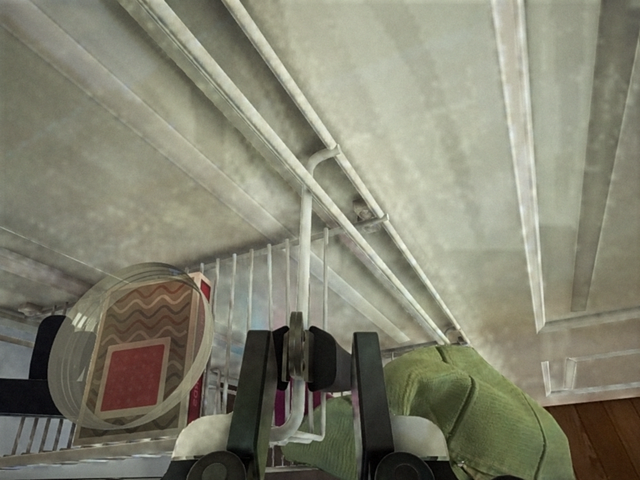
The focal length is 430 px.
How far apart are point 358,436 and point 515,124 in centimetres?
15.7

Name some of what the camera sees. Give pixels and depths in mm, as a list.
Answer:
- clear container (74, 360): 248 mm

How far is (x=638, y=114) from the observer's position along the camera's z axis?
0.19 metres

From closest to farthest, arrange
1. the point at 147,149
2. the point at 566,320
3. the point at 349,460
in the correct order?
the point at 147,149
the point at 349,460
the point at 566,320

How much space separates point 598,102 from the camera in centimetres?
19.0

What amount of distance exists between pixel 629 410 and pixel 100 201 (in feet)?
3.98

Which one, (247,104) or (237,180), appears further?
(237,180)

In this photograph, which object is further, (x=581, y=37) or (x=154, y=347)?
(x=154, y=347)

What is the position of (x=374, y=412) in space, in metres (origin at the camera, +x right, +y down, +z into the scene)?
(0.013, 0.040, 0.099)

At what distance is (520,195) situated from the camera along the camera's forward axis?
9.55 inches

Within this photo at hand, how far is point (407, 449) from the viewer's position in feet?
0.31

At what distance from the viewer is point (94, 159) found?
0.20 metres

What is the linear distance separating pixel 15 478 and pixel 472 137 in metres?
1.07

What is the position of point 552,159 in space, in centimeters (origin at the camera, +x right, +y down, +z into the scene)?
(12.4, -4.3, 22.6)

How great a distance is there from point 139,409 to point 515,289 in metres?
0.30

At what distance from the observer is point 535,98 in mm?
188

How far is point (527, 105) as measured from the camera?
0.19m

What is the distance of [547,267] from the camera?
0.35 metres
